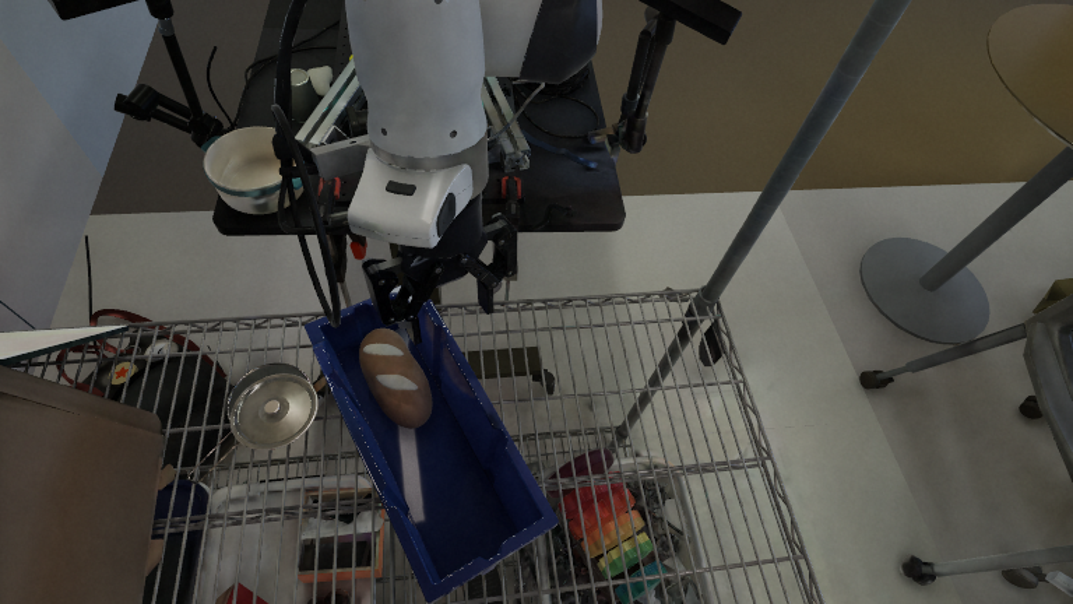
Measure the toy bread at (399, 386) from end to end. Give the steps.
Physical size ≈ 13.4 cm
Endpoints: (368, 334), (422, 424)
Size in the image = √((422 − 368)² + (424 − 334)²) = 105 px
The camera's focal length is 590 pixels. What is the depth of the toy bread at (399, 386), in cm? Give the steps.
Distance = focal length × physical size / size in the image = 590 × 13.4 / 105 = 75.3 cm
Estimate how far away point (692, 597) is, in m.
1.091
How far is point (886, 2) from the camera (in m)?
0.485
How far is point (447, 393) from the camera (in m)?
0.720
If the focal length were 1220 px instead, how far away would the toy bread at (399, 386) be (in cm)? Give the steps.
Distance = focal length × physical size / size in the image = 1220 × 13.4 / 105 = 155.7 cm
